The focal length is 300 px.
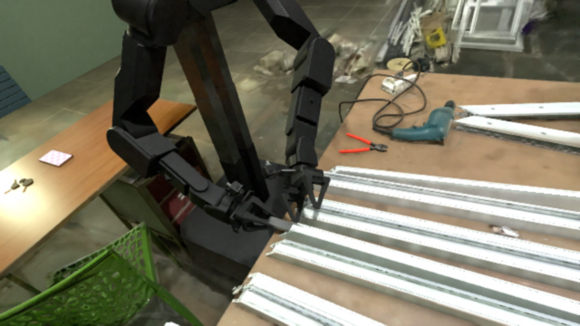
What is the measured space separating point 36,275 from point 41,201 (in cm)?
100.3

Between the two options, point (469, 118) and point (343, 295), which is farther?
point (469, 118)

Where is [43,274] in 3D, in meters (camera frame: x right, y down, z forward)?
(-1.410, 0.639, 1.691)

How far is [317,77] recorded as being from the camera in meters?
0.814

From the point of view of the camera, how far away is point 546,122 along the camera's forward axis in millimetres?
903

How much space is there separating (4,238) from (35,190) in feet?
0.703

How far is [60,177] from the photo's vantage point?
113.1cm

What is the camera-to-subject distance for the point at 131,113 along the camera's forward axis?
81.9 centimetres

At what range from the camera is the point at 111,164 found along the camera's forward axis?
1.143 m

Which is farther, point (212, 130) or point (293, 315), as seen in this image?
point (212, 130)

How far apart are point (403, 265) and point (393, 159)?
1.209ft

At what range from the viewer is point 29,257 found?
180.2cm

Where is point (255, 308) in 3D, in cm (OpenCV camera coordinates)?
(-7.0, 29.2, 59.5)

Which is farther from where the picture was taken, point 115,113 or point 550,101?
point 550,101

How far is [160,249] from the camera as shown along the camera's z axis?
1411 millimetres

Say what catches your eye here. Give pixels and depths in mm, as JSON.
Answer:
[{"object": "white profile", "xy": [339, 264], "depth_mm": 636}, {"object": "grey metal strip", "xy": [280, 222], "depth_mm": 744}, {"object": "green chair", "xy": [130, 273], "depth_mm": 890}]

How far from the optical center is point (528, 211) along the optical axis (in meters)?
0.656

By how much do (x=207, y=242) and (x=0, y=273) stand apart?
2.245ft
